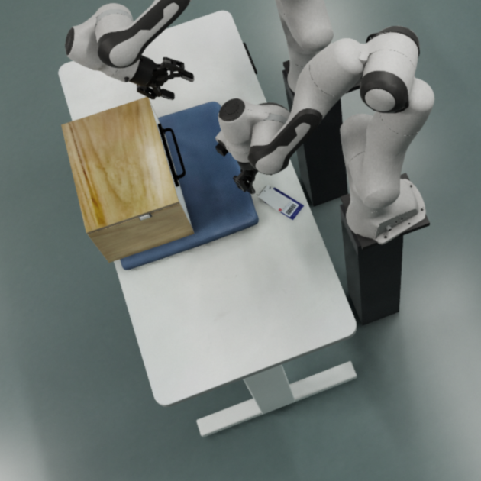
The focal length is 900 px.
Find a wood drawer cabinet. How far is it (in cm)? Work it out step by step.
Location: (118, 205)
Opposite edges: (106, 110), (151, 248)
Size in the image = √((151 − 106)² + (248 − 110)²) = 145 px
Actual size ≈ 40.1 cm
Distance = focal length × actual size ÷ size in the image = 900 × 40.1 ÷ 145 = 248.9 cm
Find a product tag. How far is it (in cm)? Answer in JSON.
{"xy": [281, 207], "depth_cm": 258.5}
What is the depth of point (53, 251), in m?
3.383
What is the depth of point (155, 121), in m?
2.454
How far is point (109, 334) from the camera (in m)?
3.222
